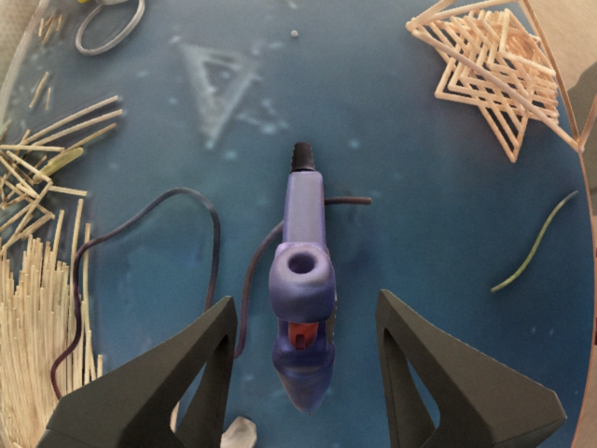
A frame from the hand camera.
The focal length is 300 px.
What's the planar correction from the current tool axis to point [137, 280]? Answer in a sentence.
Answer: To center point [137, 280] on the tool axis, the gripper moves 11.5 centimeters left and 4.1 centimeters down.
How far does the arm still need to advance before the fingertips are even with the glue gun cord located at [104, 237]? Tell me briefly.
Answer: Around 7.4 centimeters forward.
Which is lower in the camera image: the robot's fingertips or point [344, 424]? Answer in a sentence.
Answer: Point [344, 424] is lower in the camera image.
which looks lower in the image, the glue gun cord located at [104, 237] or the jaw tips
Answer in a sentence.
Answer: The jaw tips are lower in the image.
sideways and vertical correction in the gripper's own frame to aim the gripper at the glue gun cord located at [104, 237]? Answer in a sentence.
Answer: Move the gripper 14.6 centimeters left and 1.7 centimeters down.
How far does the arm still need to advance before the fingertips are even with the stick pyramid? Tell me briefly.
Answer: Around 10.5 centimeters forward.
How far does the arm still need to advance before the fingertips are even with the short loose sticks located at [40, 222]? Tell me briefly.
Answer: Around 7.8 centimeters forward.
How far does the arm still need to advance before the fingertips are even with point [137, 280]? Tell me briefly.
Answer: Around 5.8 centimeters forward.
